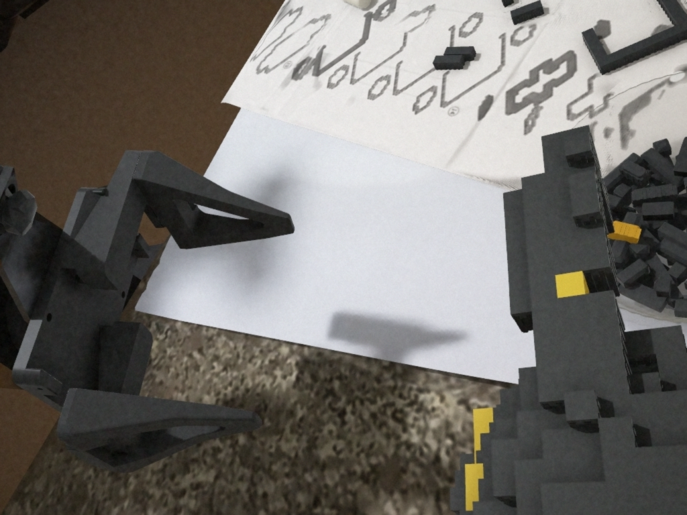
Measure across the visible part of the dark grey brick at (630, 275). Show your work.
Physical size ≈ 1.5 cm
Opposite edges: (620, 283), (646, 264)
Apparent size = √((646 − 620)² + (283 − 264)²) = 32 px
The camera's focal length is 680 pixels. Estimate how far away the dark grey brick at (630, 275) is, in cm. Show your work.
Depth = focal length × physical size / apparent size = 680 × 1.5 / 32 = 31.9 cm
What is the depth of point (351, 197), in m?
0.486
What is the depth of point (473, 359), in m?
0.379
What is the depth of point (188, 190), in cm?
33.5
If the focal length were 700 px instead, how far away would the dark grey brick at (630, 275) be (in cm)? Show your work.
Depth = focal length × physical size / apparent size = 700 × 1.5 / 32 = 32.8 cm
